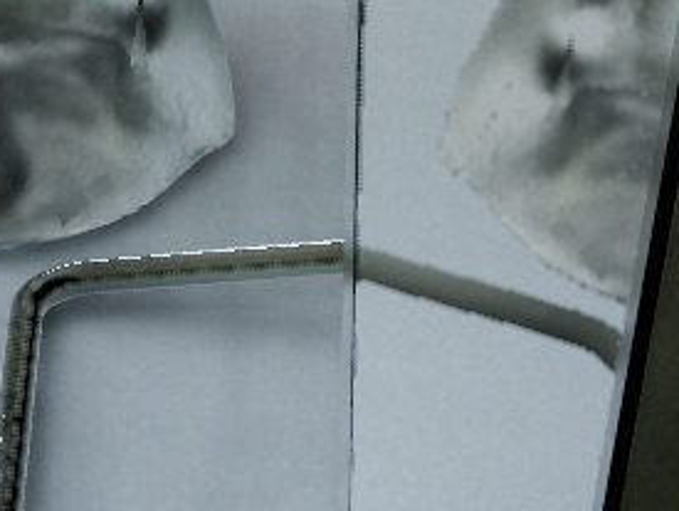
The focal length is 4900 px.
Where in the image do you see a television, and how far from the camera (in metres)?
(591, 255), 0.773 metres

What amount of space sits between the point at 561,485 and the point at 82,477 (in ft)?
2.250

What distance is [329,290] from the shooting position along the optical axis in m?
1.557

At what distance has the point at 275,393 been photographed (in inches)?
59.21

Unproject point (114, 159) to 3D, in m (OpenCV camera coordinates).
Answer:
(-0.072, -0.031, 1.578)

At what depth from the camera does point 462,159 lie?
1.062 metres

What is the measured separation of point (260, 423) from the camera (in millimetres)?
1489

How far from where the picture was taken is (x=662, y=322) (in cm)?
69.7

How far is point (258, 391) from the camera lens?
150.4 cm

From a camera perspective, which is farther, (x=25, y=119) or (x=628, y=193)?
(x=25, y=119)

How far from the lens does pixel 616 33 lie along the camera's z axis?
0.772 meters

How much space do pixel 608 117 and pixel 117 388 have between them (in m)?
0.741

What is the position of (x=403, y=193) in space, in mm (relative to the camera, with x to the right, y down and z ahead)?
(16, -16, 1253)

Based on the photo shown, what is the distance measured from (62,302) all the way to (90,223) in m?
0.040

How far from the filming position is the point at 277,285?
5.108 ft

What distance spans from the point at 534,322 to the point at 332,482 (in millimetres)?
613
